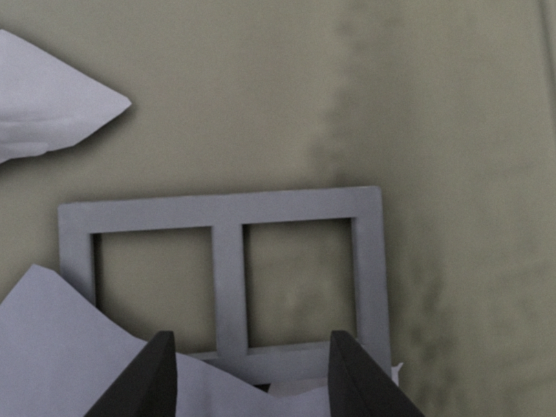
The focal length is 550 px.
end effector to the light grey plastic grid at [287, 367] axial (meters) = 0.028
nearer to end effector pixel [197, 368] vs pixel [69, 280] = pixel [197, 368]
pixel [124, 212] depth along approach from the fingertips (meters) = 0.041
